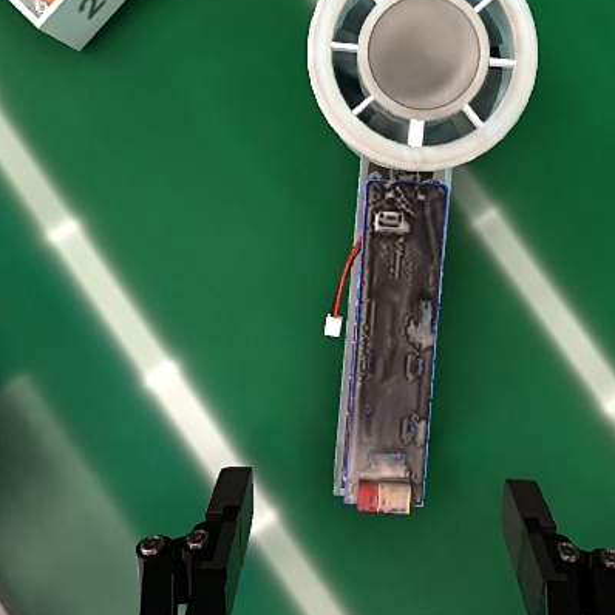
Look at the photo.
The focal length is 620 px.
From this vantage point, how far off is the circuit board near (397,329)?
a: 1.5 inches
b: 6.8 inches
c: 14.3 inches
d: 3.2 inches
b

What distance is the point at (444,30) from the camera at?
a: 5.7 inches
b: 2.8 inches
a

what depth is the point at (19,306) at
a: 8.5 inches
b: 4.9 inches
a

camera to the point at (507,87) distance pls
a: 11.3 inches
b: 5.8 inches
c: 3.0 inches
b

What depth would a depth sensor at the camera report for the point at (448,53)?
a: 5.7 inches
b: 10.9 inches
a

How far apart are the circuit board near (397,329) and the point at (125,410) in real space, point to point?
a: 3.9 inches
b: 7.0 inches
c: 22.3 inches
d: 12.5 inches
a

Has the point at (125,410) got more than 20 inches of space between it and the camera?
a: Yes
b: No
b

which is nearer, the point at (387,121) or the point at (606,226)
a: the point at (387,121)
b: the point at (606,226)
a

